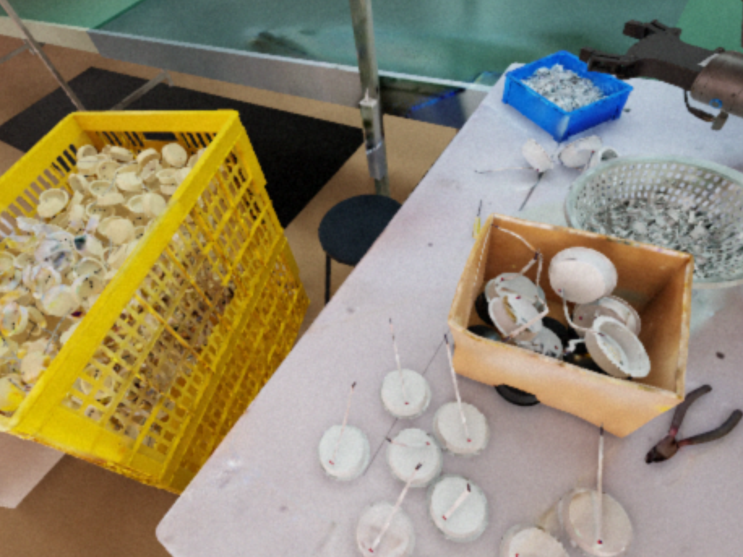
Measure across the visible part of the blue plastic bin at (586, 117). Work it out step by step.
Real size ≈ 22.4 cm
Edge pixels: (511, 69), (608, 121)
Size in pixels = √((608 − 511)² + (121 − 69)²) = 110 px
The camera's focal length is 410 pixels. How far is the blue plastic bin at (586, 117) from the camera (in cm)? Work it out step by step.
Depth = focal length × real size / size in pixels = 410 × 22.4 / 110 = 83.5 cm
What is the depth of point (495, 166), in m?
0.82
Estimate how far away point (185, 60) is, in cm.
171.9
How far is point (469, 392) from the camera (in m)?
0.57
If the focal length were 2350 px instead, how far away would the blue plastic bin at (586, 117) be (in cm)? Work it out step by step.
Depth = focal length × real size / size in pixels = 2350 × 22.4 / 110 = 478.5 cm
